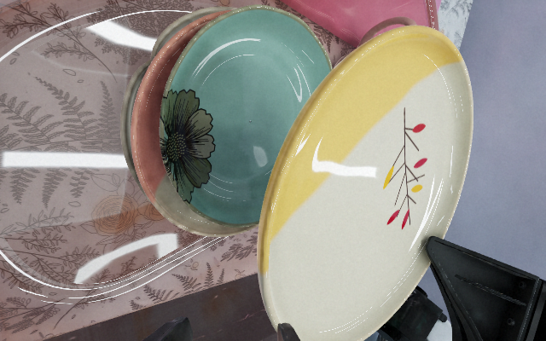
In this photo, does the point at 220,219 lie less than 580 millimetres from the point the shot was taken from? Answer: yes
How much more remote from the camera is the point at 287,85 than the point at 446,181 in millimeters? Answer: 61 millimetres
From the camera's point of view, is the point at 294,114 or the point at 287,225 farther away? Answer: the point at 294,114
What's the range from the camera to the point at 452,40 in millimeters? Answer: 640 millimetres
How far is the point at 287,225 located from the point at 287,85 in millimeters? Answer: 204 millimetres
